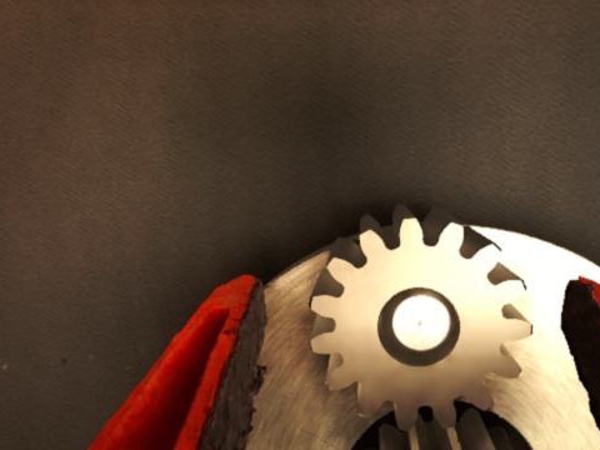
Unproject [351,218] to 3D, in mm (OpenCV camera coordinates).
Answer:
(13, -2, 125)

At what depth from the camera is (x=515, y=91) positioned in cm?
11.6

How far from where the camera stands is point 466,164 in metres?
0.120

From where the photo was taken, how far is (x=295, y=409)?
0.410 ft

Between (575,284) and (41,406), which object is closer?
(575,284)

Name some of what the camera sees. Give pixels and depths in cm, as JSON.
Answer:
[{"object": "silver gear", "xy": [360, 348], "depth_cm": 9.4}]

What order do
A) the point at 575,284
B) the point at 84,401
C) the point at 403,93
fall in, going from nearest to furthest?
the point at 575,284, the point at 403,93, the point at 84,401

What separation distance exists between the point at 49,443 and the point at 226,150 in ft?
0.316

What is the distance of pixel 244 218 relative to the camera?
5.08 inches

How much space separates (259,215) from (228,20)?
48mm

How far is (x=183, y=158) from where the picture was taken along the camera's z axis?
0.129 meters

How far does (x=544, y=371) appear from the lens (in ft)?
0.380

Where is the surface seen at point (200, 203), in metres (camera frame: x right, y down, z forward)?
(-0.025, -0.006, 0.130)

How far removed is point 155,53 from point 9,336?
86 millimetres

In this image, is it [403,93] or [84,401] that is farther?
[84,401]

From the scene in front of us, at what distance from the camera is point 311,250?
0.128m

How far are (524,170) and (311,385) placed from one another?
0.074 m

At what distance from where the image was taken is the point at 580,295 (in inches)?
3.34
